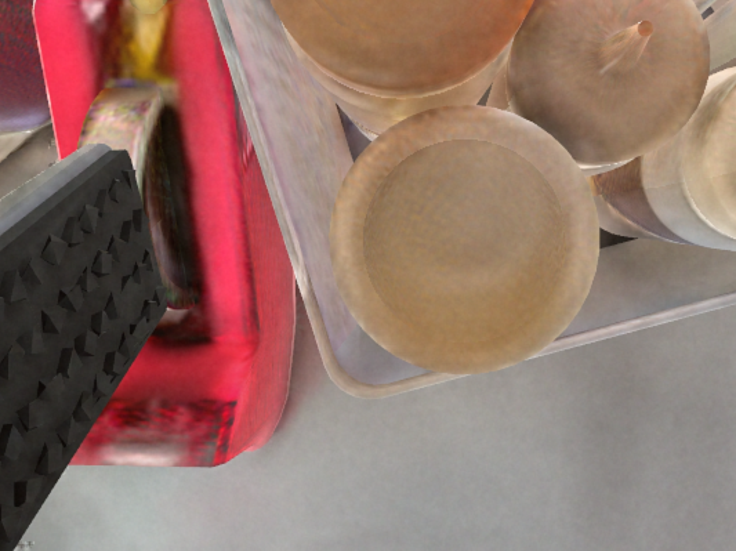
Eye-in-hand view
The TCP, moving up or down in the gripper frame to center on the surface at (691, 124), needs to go 1.3 cm down.
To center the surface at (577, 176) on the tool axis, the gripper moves 3.2 cm to the right and 1.6 cm down.
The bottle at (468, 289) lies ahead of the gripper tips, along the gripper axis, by 4.9 cm.
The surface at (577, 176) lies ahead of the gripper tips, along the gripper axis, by 6.1 cm.
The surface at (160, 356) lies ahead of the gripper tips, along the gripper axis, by 12.6 cm.
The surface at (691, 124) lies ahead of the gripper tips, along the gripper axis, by 9.3 cm.
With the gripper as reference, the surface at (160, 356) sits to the left.
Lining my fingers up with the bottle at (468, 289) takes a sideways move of 0.8 cm to the right.
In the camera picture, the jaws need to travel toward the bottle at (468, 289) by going down.
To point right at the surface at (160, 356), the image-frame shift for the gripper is down.
